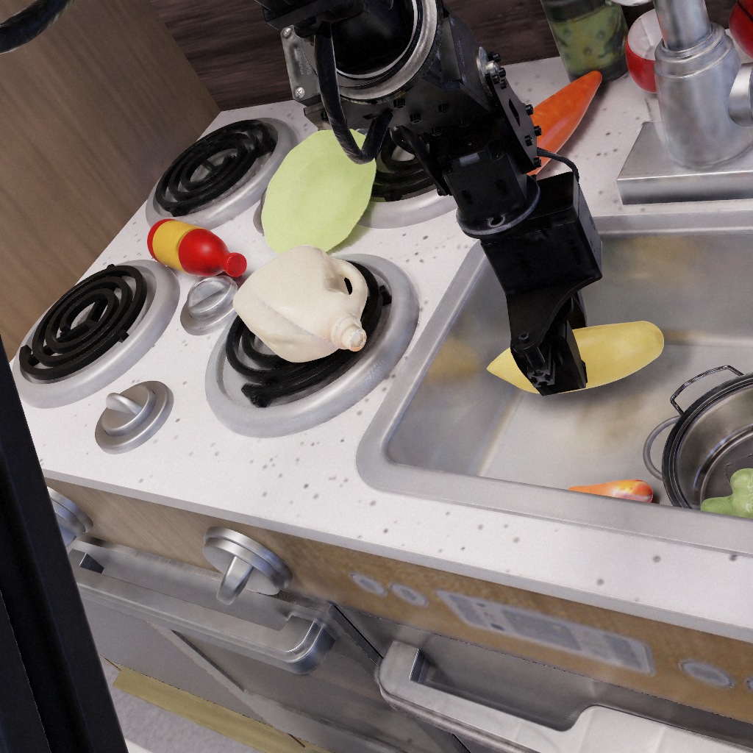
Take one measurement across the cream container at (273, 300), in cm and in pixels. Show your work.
Actual size ≈ 6.5 cm
Opposite edges: (271, 349), (350, 263)
Apparent size = sqrt((350 - 271)^2 + (349 - 263)^2) = 117 px
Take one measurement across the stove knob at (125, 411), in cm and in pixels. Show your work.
Actual size ≈ 3.6 cm
Opposite edges: (101, 418), (155, 403)
Apparent size = sqrt((155 - 101)^2 + (418 - 403)^2) = 56 px
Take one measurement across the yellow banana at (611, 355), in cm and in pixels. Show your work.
Actual size ≈ 3.0 cm
Opposite edges: (606, 324), (616, 380)
Apparent size = sqrt((616 - 606)^2 + (380 - 324)^2) = 57 px
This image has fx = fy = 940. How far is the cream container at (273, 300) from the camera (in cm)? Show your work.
Depth = focal length * actual size / apparent size = 940 * 6.5 / 117 = 52.2 cm
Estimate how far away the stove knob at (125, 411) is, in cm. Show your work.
Depth = focal length * actual size / apparent size = 940 * 3.6 / 56 = 60.4 cm
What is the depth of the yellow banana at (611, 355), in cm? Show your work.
Depth = focal length * actual size / apparent size = 940 * 3.0 / 57 = 49.5 cm
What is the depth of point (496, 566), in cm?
39.2
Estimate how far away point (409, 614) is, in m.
0.504
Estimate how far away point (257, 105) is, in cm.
83.5
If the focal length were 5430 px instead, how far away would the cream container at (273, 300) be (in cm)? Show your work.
Depth = focal length * actual size / apparent size = 5430 * 6.5 / 117 = 301.7 cm
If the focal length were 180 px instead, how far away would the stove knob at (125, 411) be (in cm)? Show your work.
Depth = focal length * actual size / apparent size = 180 * 3.6 / 56 = 11.6 cm
